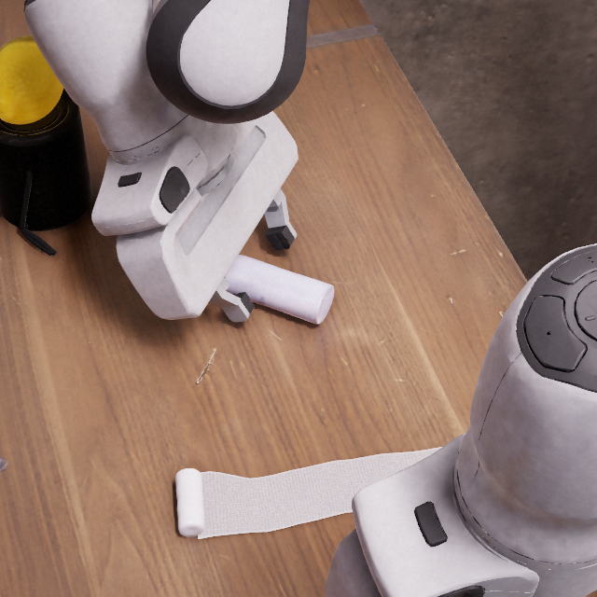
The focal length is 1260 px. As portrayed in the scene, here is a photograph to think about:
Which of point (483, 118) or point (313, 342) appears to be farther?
point (483, 118)

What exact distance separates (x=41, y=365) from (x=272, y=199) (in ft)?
0.730

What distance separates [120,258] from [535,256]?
3.782 feet

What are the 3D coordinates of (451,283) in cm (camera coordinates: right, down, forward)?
(12.5, -1.3, 102.6)

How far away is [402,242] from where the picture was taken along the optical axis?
1.057 meters

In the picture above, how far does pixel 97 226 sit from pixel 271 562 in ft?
0.884

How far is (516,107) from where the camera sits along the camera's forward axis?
67.41 inches

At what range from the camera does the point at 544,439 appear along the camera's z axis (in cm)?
48.6

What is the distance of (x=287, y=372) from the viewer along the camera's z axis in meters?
0.960

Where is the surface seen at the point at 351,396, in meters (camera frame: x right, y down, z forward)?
(0.040, 0.074, 0.944)

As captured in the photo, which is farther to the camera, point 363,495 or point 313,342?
point 313,342

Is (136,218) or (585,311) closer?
(585,311)

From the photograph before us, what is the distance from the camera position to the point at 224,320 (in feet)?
3.269

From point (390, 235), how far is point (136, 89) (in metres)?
0.286

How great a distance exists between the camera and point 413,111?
117.7 cm

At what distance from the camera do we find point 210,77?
2.544 ft

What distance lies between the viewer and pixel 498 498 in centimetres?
54.4
